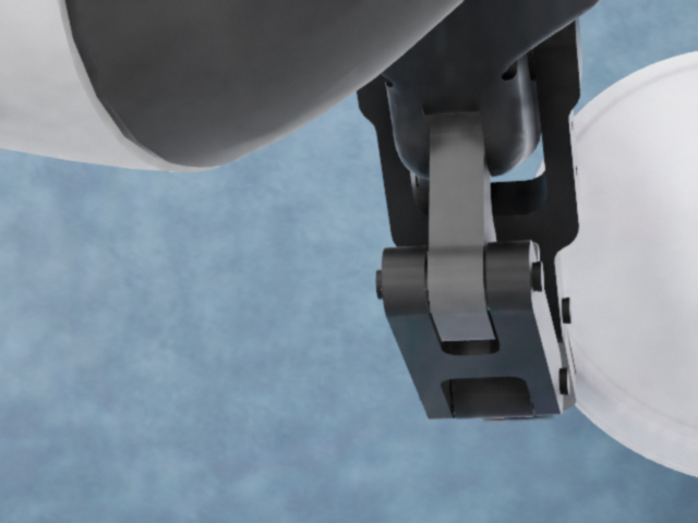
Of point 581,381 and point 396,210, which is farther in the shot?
point 581,381

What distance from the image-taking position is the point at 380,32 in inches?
8.69

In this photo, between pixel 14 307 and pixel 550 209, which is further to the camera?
pixel 14 307

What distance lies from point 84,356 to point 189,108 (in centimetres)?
38.9

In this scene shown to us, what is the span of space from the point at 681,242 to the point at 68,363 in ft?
0.576

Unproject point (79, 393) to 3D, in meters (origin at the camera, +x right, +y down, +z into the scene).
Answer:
(-0.067, 0.033, 0.591)

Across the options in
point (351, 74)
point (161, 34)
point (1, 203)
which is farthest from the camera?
point (1, 203)

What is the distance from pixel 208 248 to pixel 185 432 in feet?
0.172

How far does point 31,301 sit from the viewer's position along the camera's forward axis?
1.983 ft

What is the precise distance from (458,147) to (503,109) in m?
0.010

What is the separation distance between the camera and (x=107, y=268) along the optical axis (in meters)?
0.609

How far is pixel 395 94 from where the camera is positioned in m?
0.386

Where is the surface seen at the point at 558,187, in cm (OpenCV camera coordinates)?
(3.7, -1.3, 41.9)

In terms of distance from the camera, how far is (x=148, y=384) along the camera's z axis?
0.592 metres

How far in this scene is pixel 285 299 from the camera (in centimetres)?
60.3

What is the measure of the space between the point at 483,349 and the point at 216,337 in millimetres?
206

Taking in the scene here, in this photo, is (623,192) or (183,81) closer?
(183,81)

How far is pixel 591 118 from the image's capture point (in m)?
0.509

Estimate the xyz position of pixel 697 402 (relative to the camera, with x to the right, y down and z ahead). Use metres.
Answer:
(0.070, 0.028, 0.475)

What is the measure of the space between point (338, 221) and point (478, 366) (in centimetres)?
21.3

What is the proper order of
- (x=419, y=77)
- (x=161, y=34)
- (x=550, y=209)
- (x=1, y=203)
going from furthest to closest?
1. (x=1, y=203)
2. (x=550, y=209)
3. (x=419, y=77)
4. (x=161, y=34)

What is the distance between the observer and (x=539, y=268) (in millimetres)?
381

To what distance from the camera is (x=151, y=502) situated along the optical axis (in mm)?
576
